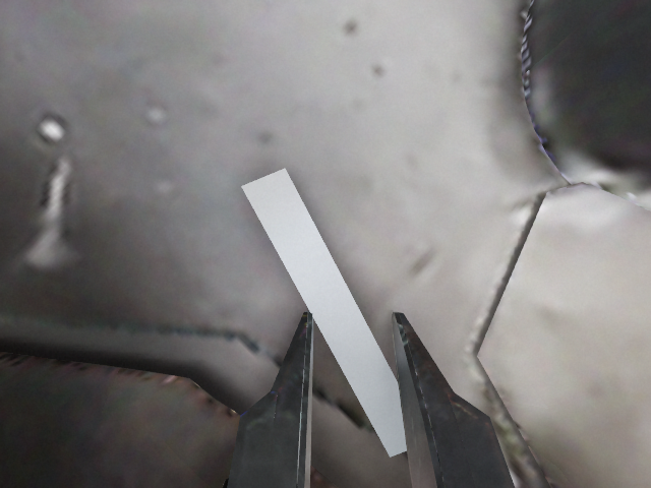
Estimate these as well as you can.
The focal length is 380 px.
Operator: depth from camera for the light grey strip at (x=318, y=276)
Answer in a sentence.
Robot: The depth of the light grey strip at (x=318, y=276) is 0.100m.
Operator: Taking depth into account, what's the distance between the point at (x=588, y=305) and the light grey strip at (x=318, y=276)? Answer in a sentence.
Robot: The 3D distance between the point at (x=588, y=305) and the light grey strip at (x=318, y=276) comes to 0.066m.
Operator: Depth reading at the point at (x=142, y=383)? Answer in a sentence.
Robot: From the viewpoint of this photo, the point at (x=142, y=383) is 0.094m away.
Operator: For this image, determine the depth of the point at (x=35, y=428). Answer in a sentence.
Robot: Seen from the camera, the point at (x=35, y=428) lies at a depth of 0.085m.
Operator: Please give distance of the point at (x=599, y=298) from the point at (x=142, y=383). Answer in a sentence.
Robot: The distance of the point at (x=599, y=298) from the point at (x=142, y=383) is about 0.113m.
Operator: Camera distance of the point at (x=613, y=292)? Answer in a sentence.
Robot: The camera's distance to the point at (x=613, y=292) comes out to 0.092m.
